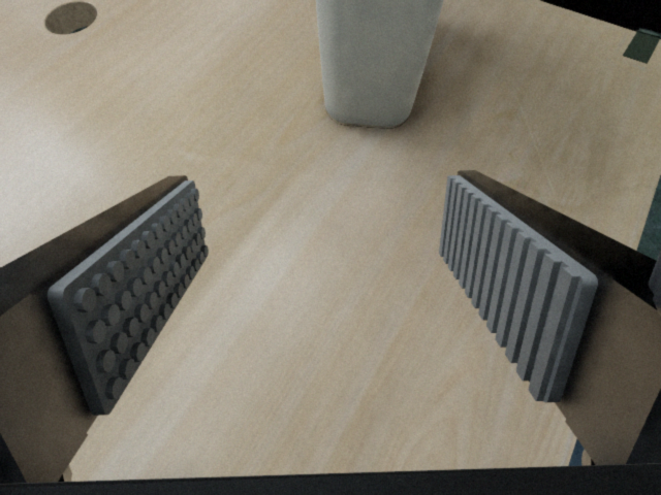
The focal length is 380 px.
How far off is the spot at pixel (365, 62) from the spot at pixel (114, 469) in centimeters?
27.8 cm
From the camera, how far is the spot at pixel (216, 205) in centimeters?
27.2 cm
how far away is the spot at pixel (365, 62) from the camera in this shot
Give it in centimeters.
24.4 cm
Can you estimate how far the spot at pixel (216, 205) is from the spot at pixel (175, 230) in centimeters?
19.7 cm
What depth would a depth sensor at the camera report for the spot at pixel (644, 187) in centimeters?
27.3 cm
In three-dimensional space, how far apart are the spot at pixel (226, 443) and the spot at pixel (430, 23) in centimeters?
26.6 cm
